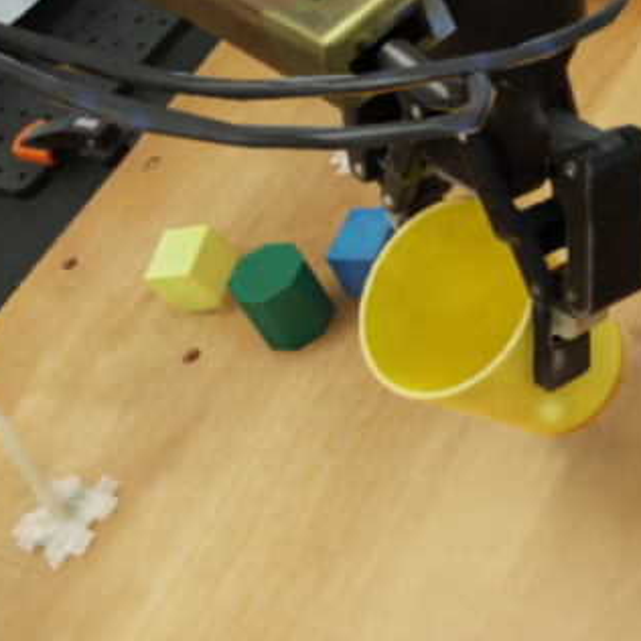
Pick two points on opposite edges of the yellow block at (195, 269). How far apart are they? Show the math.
Real size ≈ 4.5 cm
Endpoints: (178, 309), (213, 229)
Size in the image = √((213 - 178)² + (309 - 229)²) = 87 px
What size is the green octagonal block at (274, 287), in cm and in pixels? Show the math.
Real size ≈ 5.2 cm
Endpoints: (251, 252), (311, 342)
Size in the image = √((311 - 251)² + (342 - 252)²) = 108 px
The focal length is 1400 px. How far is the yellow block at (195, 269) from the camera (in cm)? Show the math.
Depth = focal length · real size / size in the image = 1400 · 4.5 / 87 = 72.4 cm
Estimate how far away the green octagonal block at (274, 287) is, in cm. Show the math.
Depth = focal length · real size / size in the image = 1400 · 5.2 / 108 = 67.4 cm
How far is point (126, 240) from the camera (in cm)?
78.3
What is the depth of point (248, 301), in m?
0.652
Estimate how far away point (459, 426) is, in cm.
60.7
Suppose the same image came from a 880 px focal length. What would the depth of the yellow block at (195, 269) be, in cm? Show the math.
Depth = focal length · real size / size in the image = 880 · 4.5 / 87 = 45.5 cm
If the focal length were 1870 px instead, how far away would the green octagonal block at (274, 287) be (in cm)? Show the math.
Depth = focal length · real size / size in the image = 1870 · 5.2 / 108 = 90.0 cm
